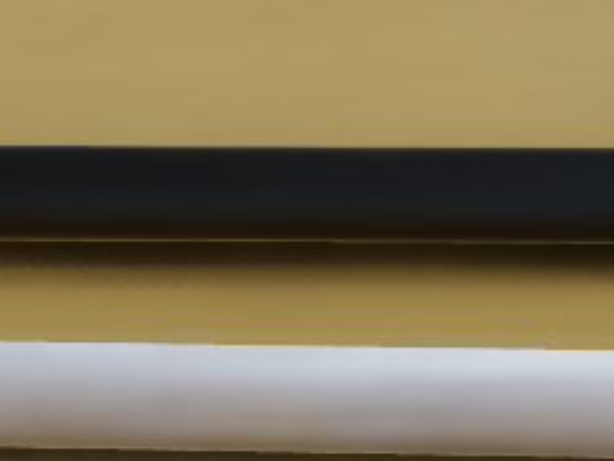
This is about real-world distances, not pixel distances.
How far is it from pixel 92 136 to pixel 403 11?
0.039 metres

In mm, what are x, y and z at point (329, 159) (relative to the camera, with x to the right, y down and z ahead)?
(2, -7, 440)

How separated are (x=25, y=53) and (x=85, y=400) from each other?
2.96 inches

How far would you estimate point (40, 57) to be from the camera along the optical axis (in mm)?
479

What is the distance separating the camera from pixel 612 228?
1.435 feet

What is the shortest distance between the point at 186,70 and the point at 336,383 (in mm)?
72

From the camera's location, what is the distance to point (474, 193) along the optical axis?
0.437 m

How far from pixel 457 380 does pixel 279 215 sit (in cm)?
3.7

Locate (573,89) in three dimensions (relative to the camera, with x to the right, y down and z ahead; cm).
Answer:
(2.7, -1.4, 46.8)

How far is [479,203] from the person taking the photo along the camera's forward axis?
43.8 cm

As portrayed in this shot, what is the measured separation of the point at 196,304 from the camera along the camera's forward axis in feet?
1.439

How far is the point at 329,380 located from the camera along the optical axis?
0.411 metres

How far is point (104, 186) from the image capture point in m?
0.441

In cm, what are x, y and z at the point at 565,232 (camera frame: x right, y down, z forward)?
(2.5, 0.0, 43.8)

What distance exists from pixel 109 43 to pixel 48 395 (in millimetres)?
75

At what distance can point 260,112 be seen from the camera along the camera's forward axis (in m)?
0.467

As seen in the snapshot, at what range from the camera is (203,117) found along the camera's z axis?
0.467 metres
